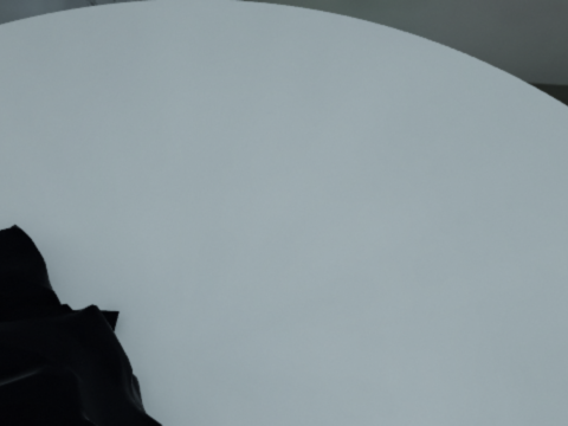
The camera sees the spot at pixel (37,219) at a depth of 47.4 centimetres.
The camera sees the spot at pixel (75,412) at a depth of 25.2 centimetres.
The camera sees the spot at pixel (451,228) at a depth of 49.7 centimetres.
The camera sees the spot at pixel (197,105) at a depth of 57.3 centimetres.
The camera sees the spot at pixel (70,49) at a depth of 61.8 centimetres.
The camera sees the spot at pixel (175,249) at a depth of 46.5 centimetres.
